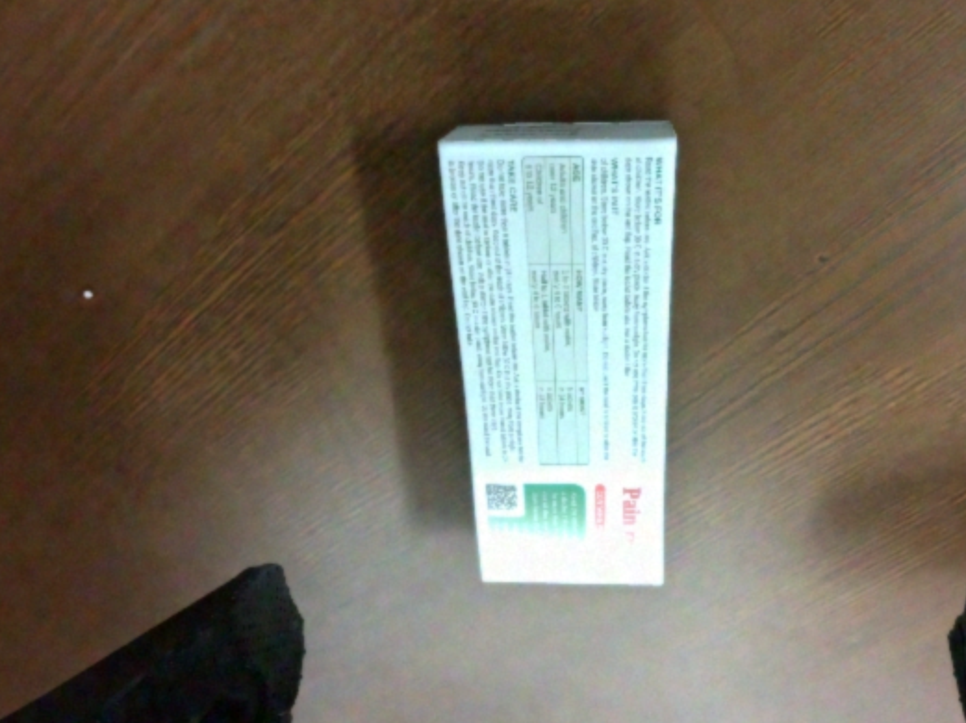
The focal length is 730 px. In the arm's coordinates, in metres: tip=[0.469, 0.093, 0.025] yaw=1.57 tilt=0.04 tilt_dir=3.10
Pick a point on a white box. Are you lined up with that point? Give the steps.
White box: pixel (540, 210)
Going straight down, the gripper lands at: (623, 318)
Offset right in the picture ≈ -0.018 m
Offset up in the picture ≈ 0.025 m
Picture right, in the arm's axes = (cos(yaw), sin(yaw)) = (cos(1.57), sin(1.57)) = (0.001, 1.000)
Picture up, in the arm's axes = (-sin(yaw), cos(yaw)) = (-1.000, 0.001)
Move = offset right · picture right + offset up · picture up = -0.018 · (0.001, 1.000) + 0.025 · (-1.000, 0.001) = (-0.025, -0.018) m
Goal = tip + move = (0.469, 0.093) + (-0.025, -0.018) = (0.444, 0.075) m
Distance to move = √((-0.025)² + (-0.018)²) = 0.031 m
Lined up (within 0.02 m)? 0.031 ≥ 0.02, so no
